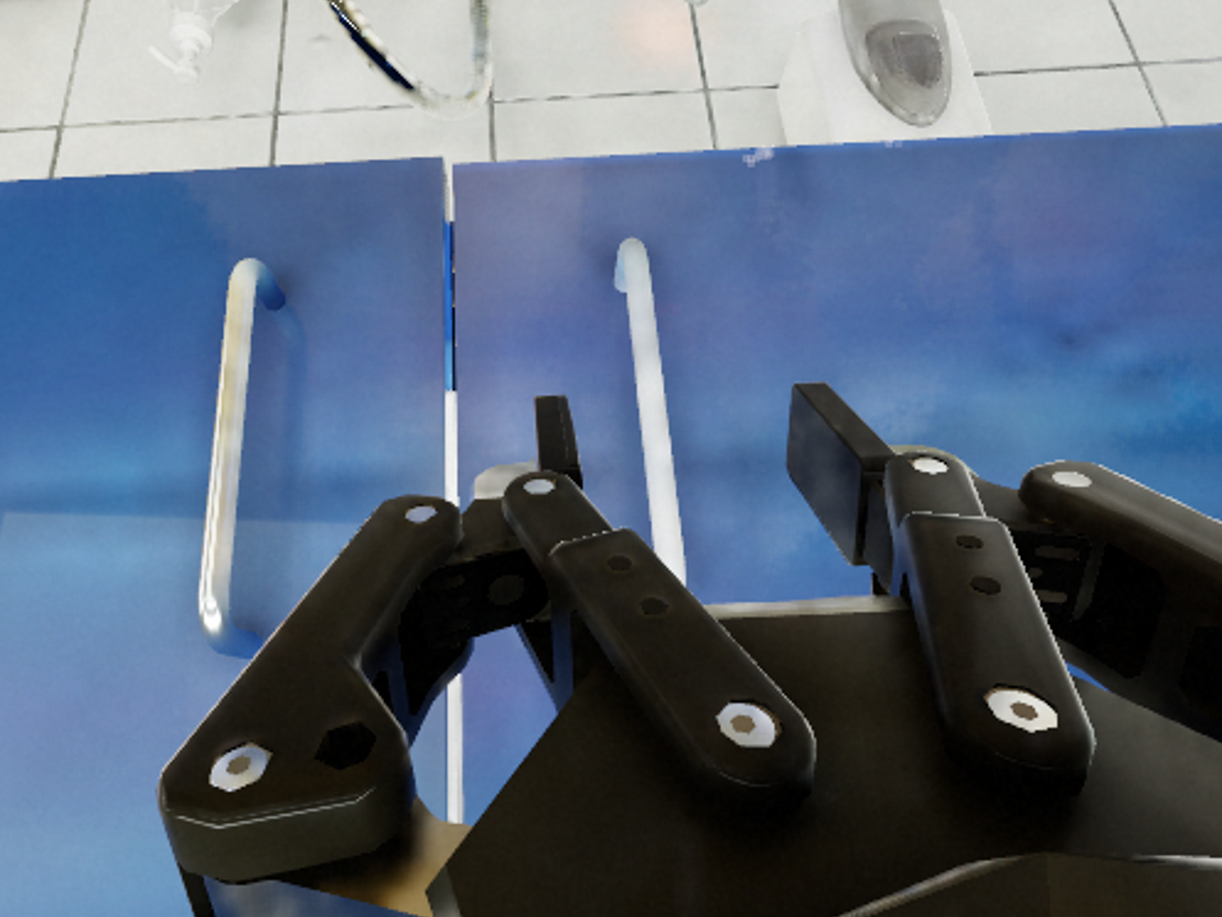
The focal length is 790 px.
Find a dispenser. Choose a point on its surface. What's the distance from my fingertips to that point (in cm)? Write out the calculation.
Where the fingertips would meet: pixel (676, 428), depth ≈ 17.3 cm
Dispenser: pixel (888, 40), depth ≈ 61.9 cm
Forward = object depth - fingertip depth = 61.9 - 17.3 = 44.6 cm
Right of the fingertips ≈ 24.8 cm
Down from the fingertips ≈ -28.7 cm
Distance = √(forward² + right² + down²) = √(44.6² + 24.8² + (-28.7)²) = 58.5 cm
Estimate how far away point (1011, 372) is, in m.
0.230
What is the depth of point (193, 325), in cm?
24.2
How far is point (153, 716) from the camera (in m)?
0.201
